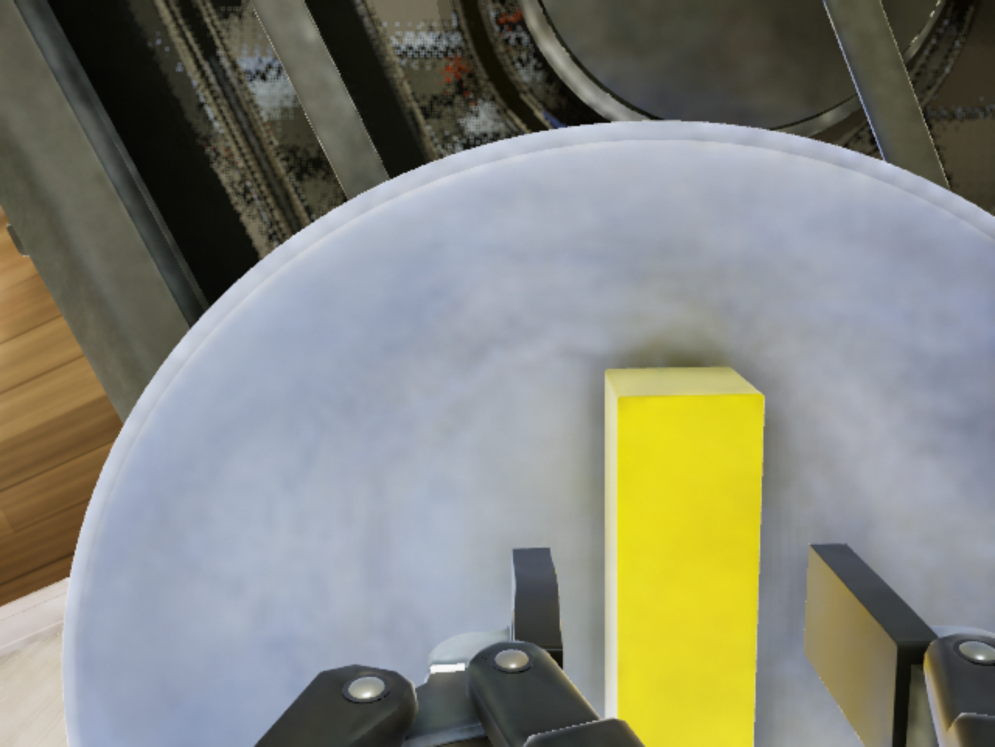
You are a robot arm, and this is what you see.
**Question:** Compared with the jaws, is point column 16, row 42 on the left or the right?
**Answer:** Left

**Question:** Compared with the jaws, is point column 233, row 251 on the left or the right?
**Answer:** Left

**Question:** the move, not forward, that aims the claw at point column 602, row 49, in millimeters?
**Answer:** Left by 8 mm, up by 103 mm

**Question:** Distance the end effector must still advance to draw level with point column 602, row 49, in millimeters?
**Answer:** ~68 mm

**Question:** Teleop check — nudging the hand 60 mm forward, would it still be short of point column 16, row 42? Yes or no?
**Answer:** No

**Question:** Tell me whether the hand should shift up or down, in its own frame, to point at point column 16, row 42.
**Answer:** Up

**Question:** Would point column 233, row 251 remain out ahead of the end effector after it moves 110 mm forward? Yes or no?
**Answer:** No

